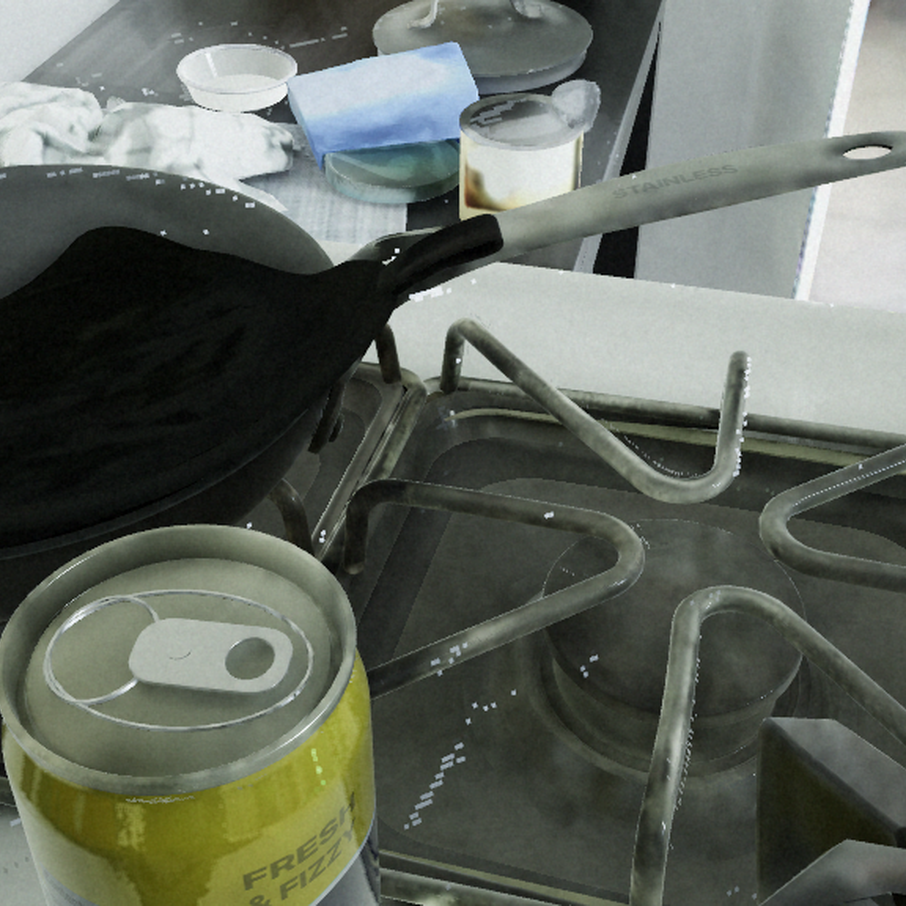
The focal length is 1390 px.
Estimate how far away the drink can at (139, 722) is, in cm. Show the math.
Actual span ~ 5.3 cm
Opposite edges: (1, 730), (370, 710)
Span in pixels = sqrt((370 - 1)**2 + (730 - 710)**2) = 370 px
Distance from the camera = focal length * actual span / span in pixels = 1390 * 5.3 / 370 = 19.9 cm
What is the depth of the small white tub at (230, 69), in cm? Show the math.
Actual span ~ 8.7 cm
Opposite edges: (179, 77), (289, 77)
Span in pixels = 289 - 179 = 110 px
Distance from the camera = focal length * actual span / span in pixels = 1390 * 8.7 / 110 = 109.9 cm
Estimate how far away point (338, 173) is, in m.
0.973
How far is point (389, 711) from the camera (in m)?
0.410
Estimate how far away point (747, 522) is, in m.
0.483
